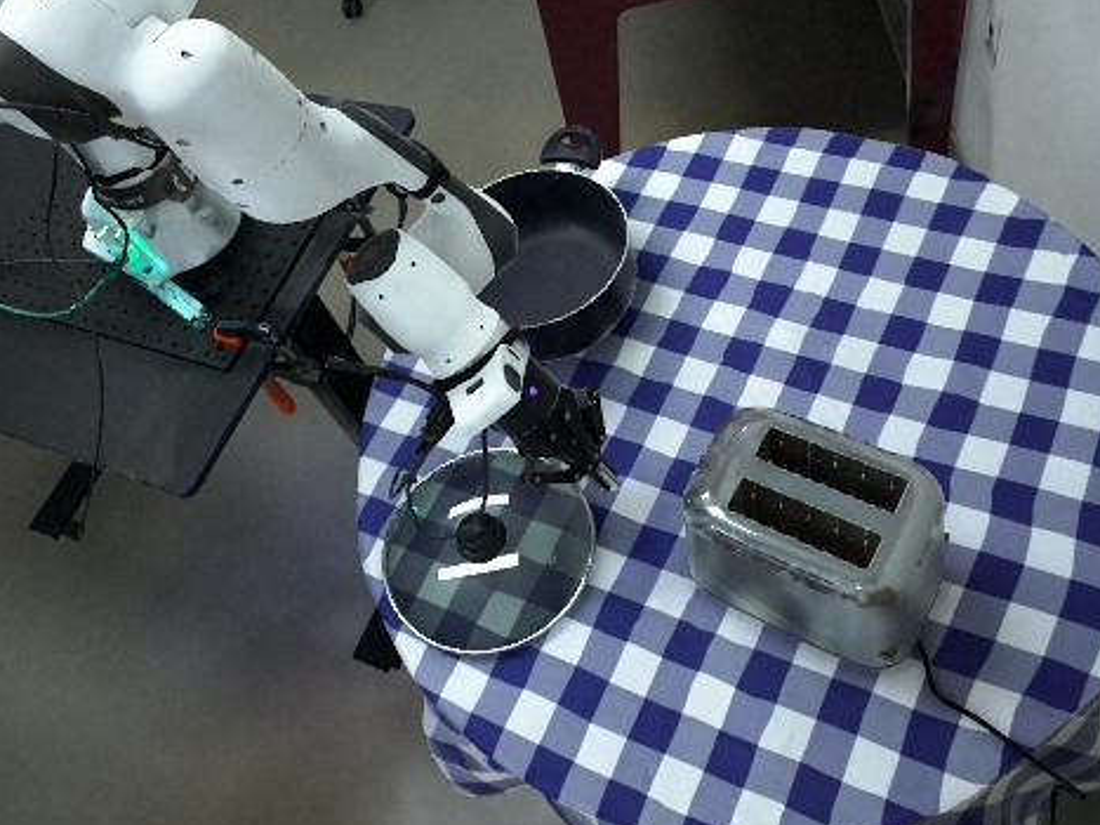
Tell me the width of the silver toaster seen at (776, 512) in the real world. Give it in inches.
10.2
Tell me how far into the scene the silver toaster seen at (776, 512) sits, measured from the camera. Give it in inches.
39.9
